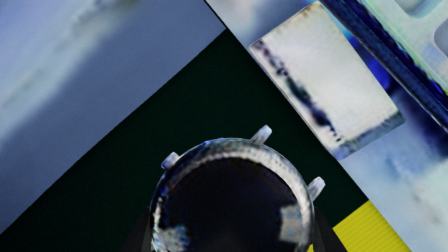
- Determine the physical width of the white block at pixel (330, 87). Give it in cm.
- about 3.1 centimeters
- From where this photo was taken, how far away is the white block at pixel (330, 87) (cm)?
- about 18.2 centimeters
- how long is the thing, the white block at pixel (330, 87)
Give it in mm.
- about 58 millimeters
